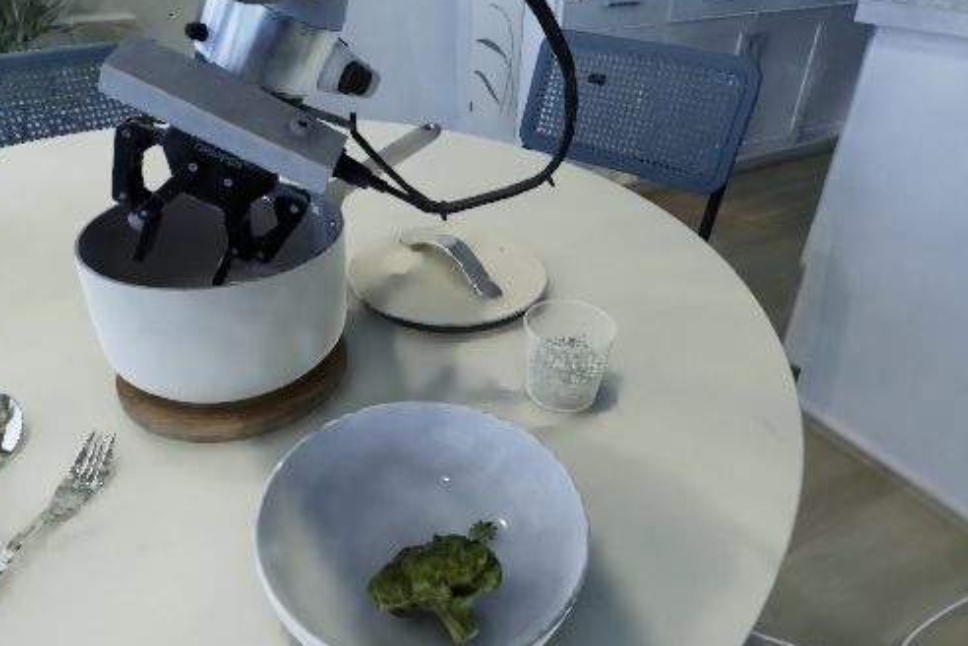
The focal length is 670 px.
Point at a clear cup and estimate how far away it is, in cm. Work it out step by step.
Pixel: (561, 390)
Opposite edges: (570, 299), (570, 411)
Size in the image = 411 − 299 = 112 px
Physical size ≈ 8.8 cm
Depth = focal length × physical size ÷ size in the image = 670 × 8.8 ÷ 112 = 52.6 cm
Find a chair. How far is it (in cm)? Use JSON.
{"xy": [630, 50], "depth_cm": 136.4}
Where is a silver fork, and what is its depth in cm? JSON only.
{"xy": [71, 495], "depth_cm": 43.5}
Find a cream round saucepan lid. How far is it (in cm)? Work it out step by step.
Pixel: (437, 278)
Opposite edges: (348, 279), (548, 279)
Size in the image = 548 − 348 = 200 px
Physical size ≈ 19.8 cm
Depth = focal length × physical size ÷ size in the image = 670 × 19.8 ÷ 200 = 66.3 cm
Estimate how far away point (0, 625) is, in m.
0.36
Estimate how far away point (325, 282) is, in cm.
49.0
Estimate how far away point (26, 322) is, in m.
0.61
